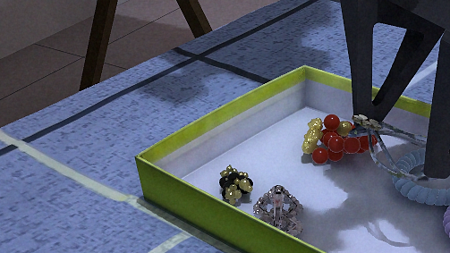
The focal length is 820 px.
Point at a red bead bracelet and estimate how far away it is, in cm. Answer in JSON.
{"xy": [327, 139], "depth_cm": 50.7}
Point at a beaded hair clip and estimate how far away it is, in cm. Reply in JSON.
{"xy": [279, 217], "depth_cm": 44.0}
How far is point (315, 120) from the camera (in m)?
0.510
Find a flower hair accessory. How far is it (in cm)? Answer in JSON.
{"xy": [376, 128], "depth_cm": 43.5}
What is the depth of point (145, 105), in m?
0.588
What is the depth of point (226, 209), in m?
0.423
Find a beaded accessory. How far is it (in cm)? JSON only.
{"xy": [240, 182], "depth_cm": 47.1}
